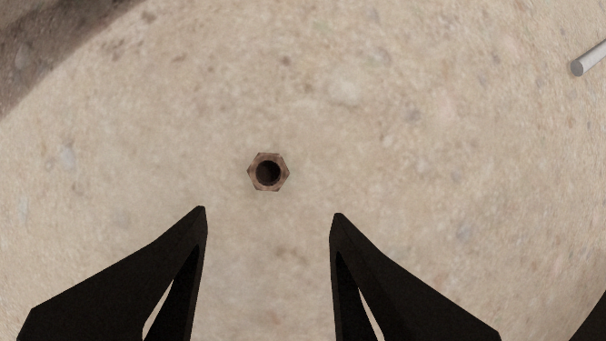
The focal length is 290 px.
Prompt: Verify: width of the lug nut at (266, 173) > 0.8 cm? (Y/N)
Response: Y.

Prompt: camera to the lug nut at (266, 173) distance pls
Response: Around 15.2 cm.

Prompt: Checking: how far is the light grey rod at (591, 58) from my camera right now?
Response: The depth is 14.6 cm.

